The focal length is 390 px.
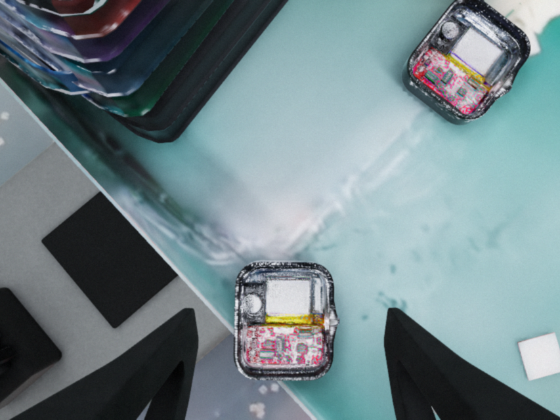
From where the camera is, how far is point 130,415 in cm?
7.5

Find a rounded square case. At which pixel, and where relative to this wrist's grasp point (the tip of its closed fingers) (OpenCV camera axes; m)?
(281,334), offset (-0.003, 0.014, 0.034)

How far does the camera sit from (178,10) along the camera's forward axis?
11.0cm

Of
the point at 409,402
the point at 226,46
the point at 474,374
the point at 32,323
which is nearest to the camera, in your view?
the point at 474,374

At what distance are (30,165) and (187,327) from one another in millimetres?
739

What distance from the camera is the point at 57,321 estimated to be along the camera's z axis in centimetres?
68.5

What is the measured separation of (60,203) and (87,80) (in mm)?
673

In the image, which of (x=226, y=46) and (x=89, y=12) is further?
(x=226, y=46)

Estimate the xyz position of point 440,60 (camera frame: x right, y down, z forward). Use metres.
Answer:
(0.065, -0.061, 0.157)

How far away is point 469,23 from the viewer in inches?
6.34

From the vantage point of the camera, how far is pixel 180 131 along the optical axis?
6.43 inches

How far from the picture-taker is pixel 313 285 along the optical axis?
156mm

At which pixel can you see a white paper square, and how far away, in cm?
(545, 347), 15.3 cm

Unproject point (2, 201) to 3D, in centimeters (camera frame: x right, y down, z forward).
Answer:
(-48.1, -1.4, 70.1)

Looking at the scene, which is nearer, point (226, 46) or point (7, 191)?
point (226, 46)

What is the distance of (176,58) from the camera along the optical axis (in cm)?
12.9

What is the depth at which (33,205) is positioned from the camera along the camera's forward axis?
0.70 metres

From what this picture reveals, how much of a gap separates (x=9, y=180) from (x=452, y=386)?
82.3 centimetres

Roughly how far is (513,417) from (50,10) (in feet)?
0.38
